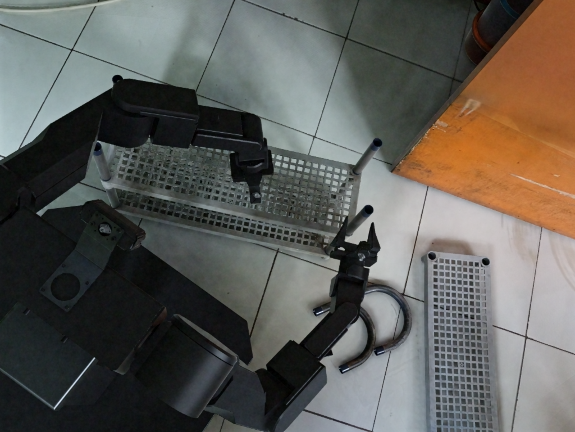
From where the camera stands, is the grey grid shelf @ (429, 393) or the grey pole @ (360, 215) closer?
the grey pole
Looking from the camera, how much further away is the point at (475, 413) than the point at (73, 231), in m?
roughly 0.23 meters
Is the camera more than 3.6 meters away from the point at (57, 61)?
nope
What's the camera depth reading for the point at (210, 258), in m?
roughly 1.63 meters
